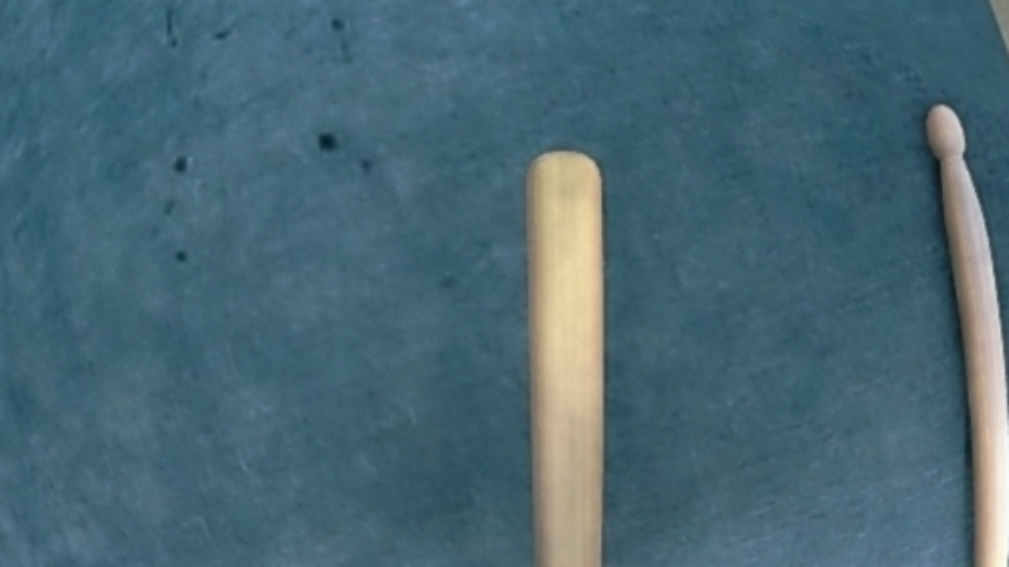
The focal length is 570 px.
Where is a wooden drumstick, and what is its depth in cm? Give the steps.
Location: (557, 461)
Opposite edges: (534, 522), (600, 520)
Size in the image = √((600 − 534)² + (522 − 520)²) = 66 px
Actual size ≈ 1.4 cm
Depth = focal length × actual size ÷ size in the image = 570 × 1.4 ÷ 66 = 12.1 cm
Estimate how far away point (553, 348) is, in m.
0.11
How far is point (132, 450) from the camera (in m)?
0.18
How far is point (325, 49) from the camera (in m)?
0.16
